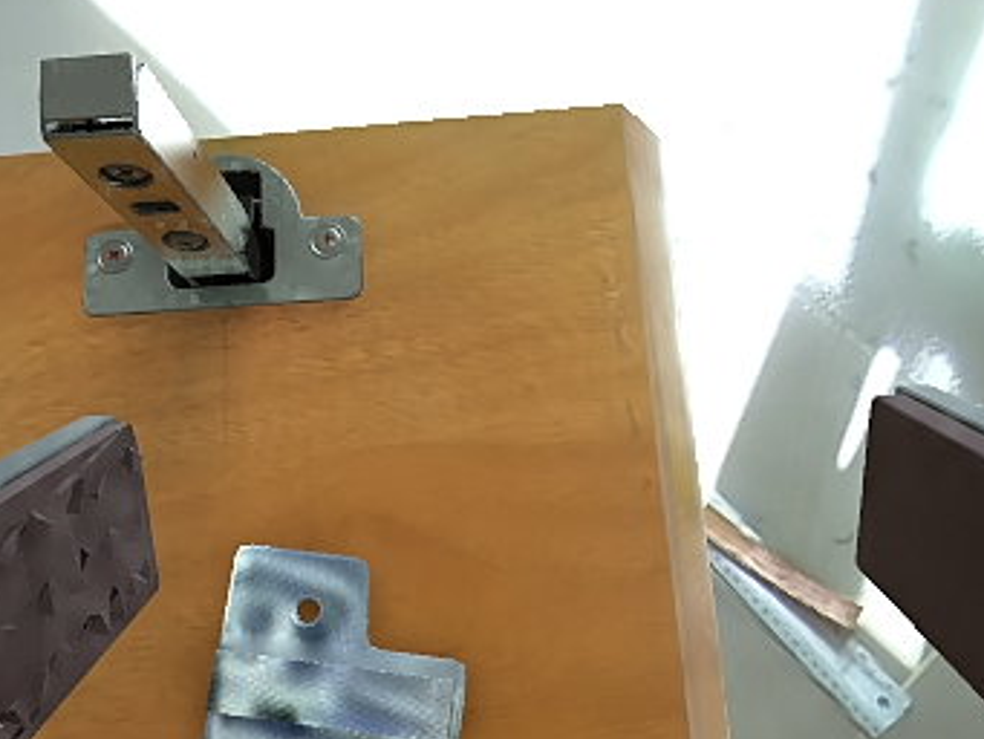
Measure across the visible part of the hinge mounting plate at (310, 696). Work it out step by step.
Actual span ≈ 5.0 cm
Endpoints: (210, 681), (461, 719)
Span in the image = √((461 − 210)² + (719 − 681)²) = 254 px
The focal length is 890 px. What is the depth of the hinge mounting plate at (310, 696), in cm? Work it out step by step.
Depth = focal length × actual span ÷ span in the image = 890 × 5.0 ÷ 254 = 17.5 cm
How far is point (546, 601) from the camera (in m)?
0.18
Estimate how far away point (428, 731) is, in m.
0.17
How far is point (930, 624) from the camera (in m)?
0.08
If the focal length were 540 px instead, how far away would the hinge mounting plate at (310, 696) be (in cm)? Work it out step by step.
Depth = focal length × actual span ÷ span in the image = 540 × 5.0 ÷ 254 = 10.6 cm
